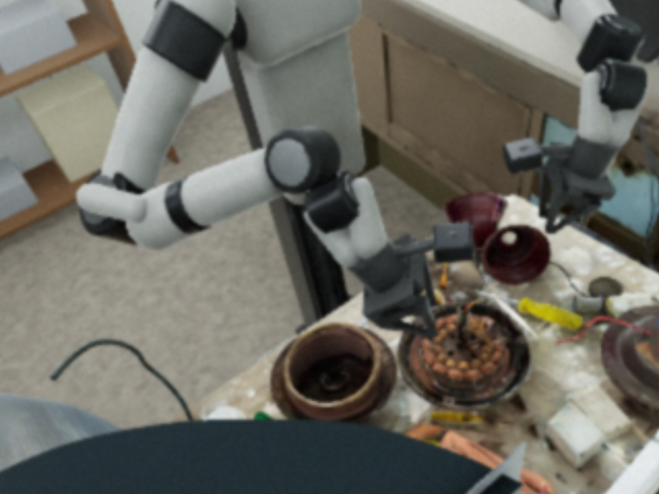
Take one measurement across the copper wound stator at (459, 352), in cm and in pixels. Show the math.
True span ≈ 12.9 cm
Edge pixels: (427, 371), (499, 329)
Span in the image = √((499 − 427)² + (371 − 329)²) = 83 px
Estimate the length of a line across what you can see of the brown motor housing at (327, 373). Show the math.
True span ≈ 19.7 cm
Edge pixels: (271, 373), (396, 373)
Span in the image = 396 − 271 = 125 px
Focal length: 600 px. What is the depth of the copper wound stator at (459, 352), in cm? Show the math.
Distance = focal length × true span ÷ span in the image = 600 × 12.9 ÷ 83 = 93.3 cm
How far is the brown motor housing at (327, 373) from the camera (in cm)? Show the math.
Distance = focal length × true span ÷ span in the image = 600 × 19.7 ÷ 125 = 94.6 cm
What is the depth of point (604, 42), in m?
0.733
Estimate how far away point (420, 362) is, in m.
0.909
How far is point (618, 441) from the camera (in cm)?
82.6
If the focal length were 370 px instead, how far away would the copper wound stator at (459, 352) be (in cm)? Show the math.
Distance = focal length × true span ÷ span in the image = 370 × 12.9 ÷ 83 = 57.5 cm
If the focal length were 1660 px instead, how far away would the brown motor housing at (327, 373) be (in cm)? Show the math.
Distance = focal length × true span ÷ span in the image = 1660 × 19.7 ÷ 125 = 261.6 cm
